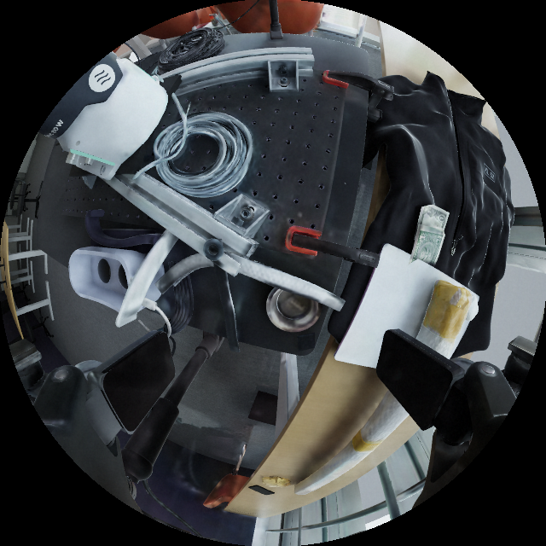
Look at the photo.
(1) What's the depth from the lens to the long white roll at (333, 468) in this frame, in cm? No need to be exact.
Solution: 28 centimetres.
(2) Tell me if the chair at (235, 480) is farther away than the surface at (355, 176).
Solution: Yes.
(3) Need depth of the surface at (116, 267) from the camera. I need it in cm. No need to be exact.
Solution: 23 centimetres.
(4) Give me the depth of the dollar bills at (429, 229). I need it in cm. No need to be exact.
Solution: 21 centimetres.
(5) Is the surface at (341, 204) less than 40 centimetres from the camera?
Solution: Yes.
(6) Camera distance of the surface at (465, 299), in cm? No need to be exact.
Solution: 18 centimetres.
